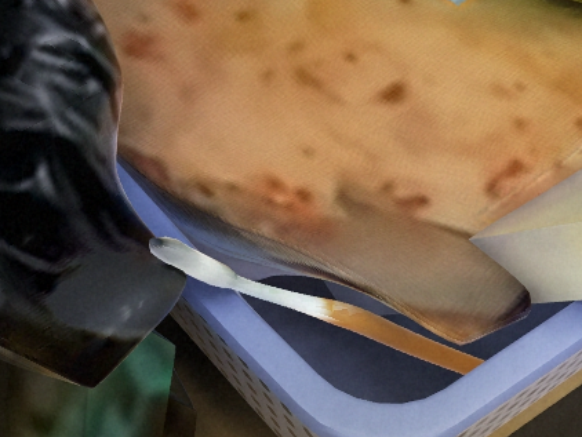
If I'm looking through this camera, how far away is the thin white-orange stick seen at (327, 312)? Give it in millimeters. Tell me briefly.
437 millimetres.
Please tell me the depth of the spot at pixel (126, 44) as seen from the camera. Give it in millimeters. Answer in a sentence.
Its depth is about 476 millimetres.
How far is the spot at pixel (499, 400) from me, looking through this camera? Give it in millimeters. Tell me briefly.
394 millimetres.
If I'm looking through this camera, how far away is the spot at pixel (424, 163)? Give it in millimeters. Tell me briefly.
About 460 millimetres.
